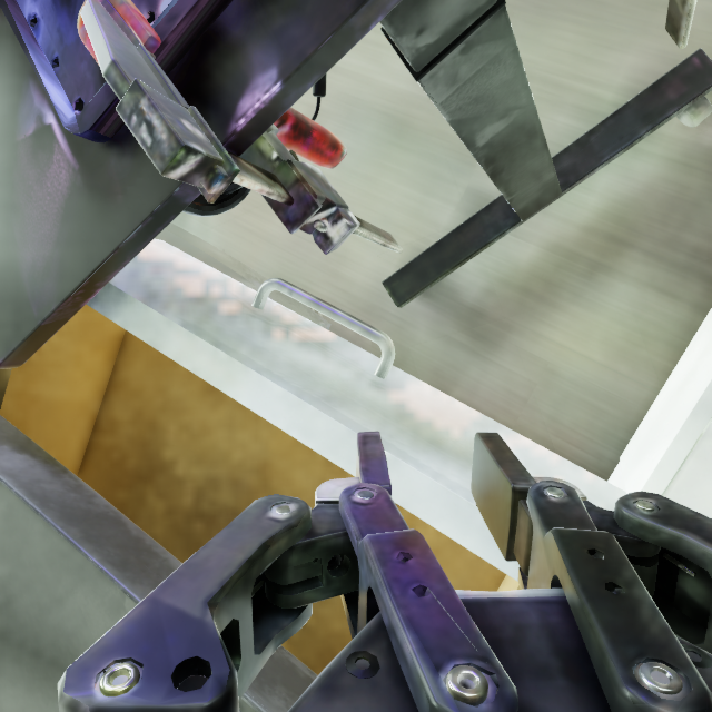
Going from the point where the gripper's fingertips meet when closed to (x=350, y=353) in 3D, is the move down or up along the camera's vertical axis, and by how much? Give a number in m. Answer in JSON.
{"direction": "up", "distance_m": 0.035}

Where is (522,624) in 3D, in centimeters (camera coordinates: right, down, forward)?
(2.7, 4.4, 8.8)

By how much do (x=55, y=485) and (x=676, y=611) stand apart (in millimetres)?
301

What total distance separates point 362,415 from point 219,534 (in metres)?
0.171

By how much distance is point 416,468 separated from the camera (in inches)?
9.45

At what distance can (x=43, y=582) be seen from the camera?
0.278 meters

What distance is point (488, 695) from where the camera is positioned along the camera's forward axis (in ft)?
0.223

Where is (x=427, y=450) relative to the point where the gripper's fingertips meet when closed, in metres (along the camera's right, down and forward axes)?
(0.014, 0.014, 0.097)

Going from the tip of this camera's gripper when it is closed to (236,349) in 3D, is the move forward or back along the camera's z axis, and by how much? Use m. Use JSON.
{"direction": "forward", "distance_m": 0.119}

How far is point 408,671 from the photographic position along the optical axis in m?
0.074

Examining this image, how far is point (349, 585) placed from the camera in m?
0.120

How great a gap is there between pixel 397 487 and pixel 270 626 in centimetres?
13.5

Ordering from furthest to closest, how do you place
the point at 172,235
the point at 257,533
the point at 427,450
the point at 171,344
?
the point at 172,235
the point at 171,344
the point at 427,450
the point at 257,533

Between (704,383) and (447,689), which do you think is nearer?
(447,689)

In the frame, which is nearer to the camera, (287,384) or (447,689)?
(447,689)

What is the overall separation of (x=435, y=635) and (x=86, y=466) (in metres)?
0.497

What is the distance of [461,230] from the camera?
0.947 meters

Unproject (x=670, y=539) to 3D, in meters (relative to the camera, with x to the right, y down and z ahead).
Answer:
(0.065, 0.038, 0.111)

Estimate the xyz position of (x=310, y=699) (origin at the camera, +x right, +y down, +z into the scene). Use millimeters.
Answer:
(-6, 47, 74)

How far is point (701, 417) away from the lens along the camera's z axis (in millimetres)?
578

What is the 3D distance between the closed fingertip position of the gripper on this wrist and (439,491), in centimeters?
7.1

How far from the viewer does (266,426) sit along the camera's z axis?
0.414 metres

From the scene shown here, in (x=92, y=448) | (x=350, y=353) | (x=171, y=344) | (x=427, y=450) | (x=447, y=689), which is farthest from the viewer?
(x=92, y=448)

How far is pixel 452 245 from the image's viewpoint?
0.955m

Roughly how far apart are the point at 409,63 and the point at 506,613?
0.384 m

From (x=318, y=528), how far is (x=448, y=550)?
269mm
